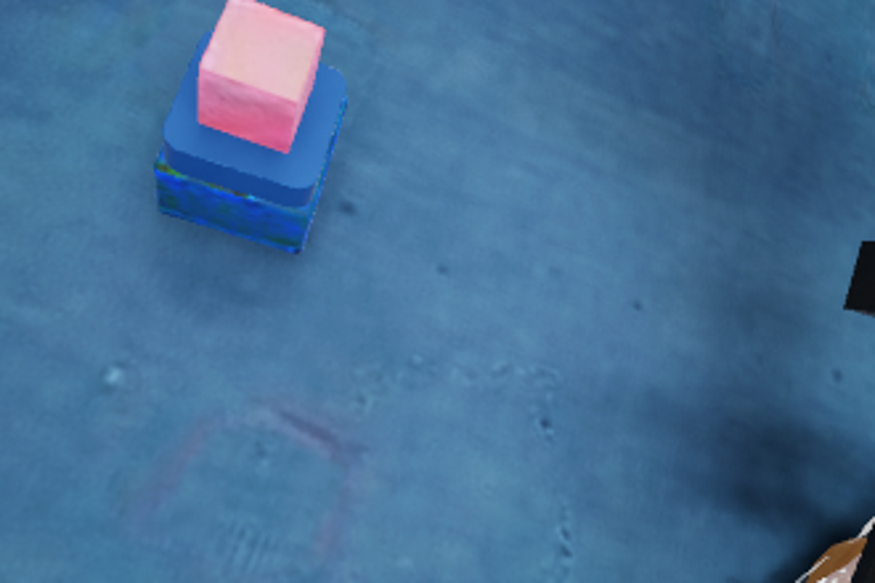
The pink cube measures 3.7 cm across.
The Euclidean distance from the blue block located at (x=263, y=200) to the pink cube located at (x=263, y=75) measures 5.7 cm.
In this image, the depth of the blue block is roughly 31.3 cm.
